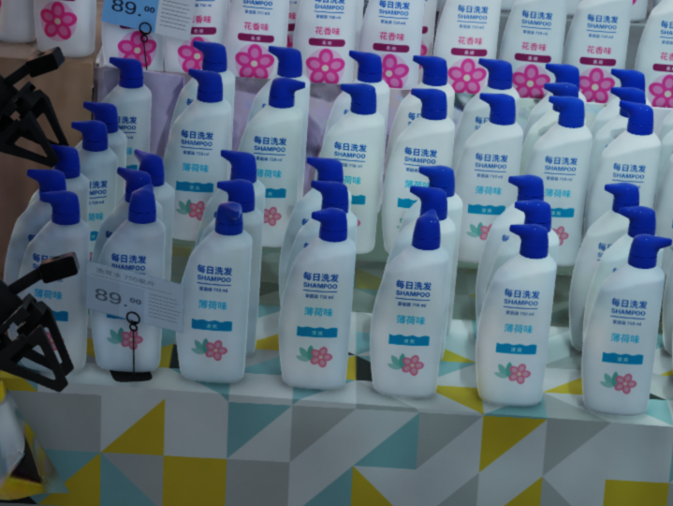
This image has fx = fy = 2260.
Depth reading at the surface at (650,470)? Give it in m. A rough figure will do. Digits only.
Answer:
3.0
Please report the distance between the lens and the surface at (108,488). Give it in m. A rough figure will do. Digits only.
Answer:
3.0
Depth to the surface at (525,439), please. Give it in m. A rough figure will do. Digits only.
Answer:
2.9
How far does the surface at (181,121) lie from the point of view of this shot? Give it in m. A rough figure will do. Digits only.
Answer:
3.1
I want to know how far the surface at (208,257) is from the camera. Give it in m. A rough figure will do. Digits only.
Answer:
2.9
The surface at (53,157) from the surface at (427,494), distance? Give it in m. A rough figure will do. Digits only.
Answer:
0.7
